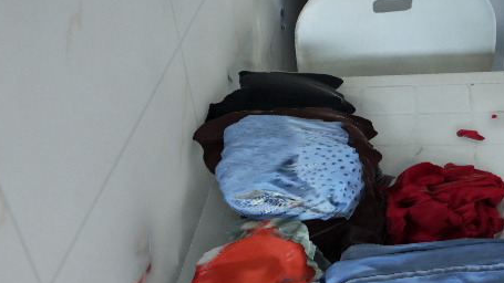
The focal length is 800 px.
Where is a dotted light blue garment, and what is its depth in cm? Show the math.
Position in the image: (320, 177)
Opposite edges: (216, 166), (364, 170)
Apparent size = sqrt((364 - 216)^2 + (170 - 166)^2) = 148 px
Real size: about 20.1 cm
Depth = focal length * real size / apparent size = 800 * 20.1 / 148 = 108.6 cm
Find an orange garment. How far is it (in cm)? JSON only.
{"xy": [259, 281], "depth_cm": 95.6}
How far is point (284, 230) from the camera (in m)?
1.01
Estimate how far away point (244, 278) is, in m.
0.96
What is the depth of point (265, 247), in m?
0.98
